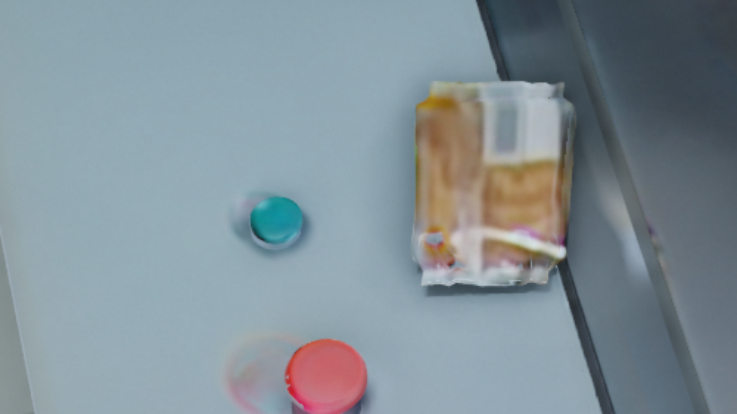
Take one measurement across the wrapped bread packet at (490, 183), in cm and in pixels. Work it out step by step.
True size ≈ 7.4 cm
Endpoints: (415, 182), (571, 185)
Size in pixels = √((571 - 415)² + (185 - 182)²) = 156 px
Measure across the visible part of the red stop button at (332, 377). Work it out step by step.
True size ≈ 3.8 cm
Endpoints: (284, 377), (367, 377)
Size in pixels = 367 - 284 = 83 px
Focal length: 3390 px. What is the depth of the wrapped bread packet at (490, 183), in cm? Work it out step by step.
Distance from the camera = focal length × true size / size in pixels = 3390 × 7.4 / 156 = 160.8 cm
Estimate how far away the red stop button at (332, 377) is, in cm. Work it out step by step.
Distance from the camera = focal length × true size / size in pixels = 3390 × 3.8 / 83 = 155.2 cm
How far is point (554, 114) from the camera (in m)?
1.616
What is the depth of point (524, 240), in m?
1.591
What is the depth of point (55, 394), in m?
1.592
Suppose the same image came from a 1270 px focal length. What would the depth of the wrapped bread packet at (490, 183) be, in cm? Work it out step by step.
Distance from the camera = focal length × true size / size in pixels = 1270 × 7.4 / 156 = 60.2 cm
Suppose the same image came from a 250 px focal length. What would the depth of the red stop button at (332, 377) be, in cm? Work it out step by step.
Distance from the camera = focal length × true size / size in pixels = 250 × 3.8 / 83 = 11.4 cm
